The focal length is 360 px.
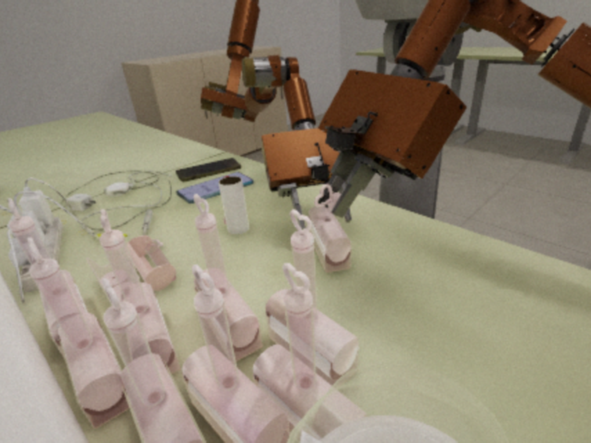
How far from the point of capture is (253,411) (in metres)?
0.308

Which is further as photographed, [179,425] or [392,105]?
[392,105]

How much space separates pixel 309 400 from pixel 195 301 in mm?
134

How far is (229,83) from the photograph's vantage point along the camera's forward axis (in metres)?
0.937

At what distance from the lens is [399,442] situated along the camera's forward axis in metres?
0.163

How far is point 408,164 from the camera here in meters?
0.352

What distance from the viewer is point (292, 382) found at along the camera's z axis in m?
0.330

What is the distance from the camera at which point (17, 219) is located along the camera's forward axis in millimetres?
414

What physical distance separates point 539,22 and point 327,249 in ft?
1.211

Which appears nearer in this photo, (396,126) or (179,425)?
(179,425)

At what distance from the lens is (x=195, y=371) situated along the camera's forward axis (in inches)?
13.83

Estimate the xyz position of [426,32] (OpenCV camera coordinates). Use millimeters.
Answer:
(138, -198, 376)

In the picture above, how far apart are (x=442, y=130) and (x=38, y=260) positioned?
15.44 inches

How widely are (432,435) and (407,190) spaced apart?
0.861 metres

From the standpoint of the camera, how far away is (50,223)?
692 mm

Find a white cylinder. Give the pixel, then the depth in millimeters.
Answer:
(240, 216), 663 millimeters

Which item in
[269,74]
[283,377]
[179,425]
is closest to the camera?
[179,425]

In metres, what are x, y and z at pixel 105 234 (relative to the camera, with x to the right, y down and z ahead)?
(-0.192, 0.013, 0.372)
